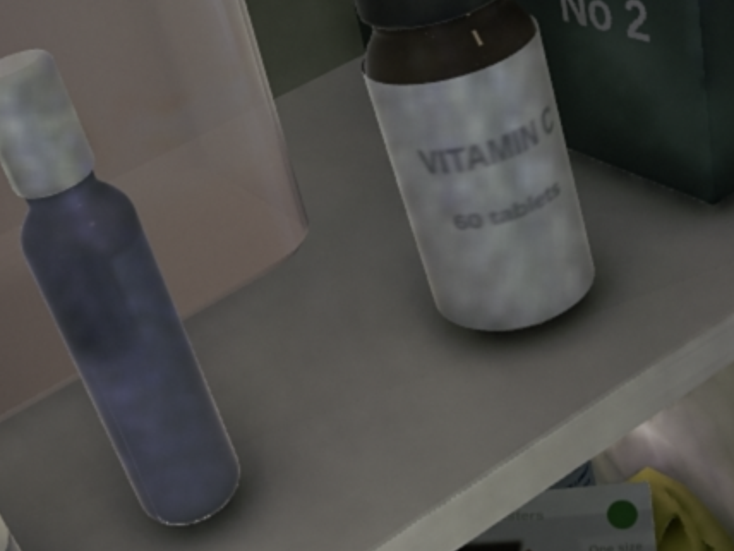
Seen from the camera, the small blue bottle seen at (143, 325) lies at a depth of 10.4 inches.
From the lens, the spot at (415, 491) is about 11.2 inches away.
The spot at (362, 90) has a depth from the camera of 20.1 inches.
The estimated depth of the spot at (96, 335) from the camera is 10.3 inches.
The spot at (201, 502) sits 11.3 inches from the camera.
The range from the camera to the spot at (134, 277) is 10.2 inches.
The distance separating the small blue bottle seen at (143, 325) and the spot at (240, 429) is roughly 2.7 inches.
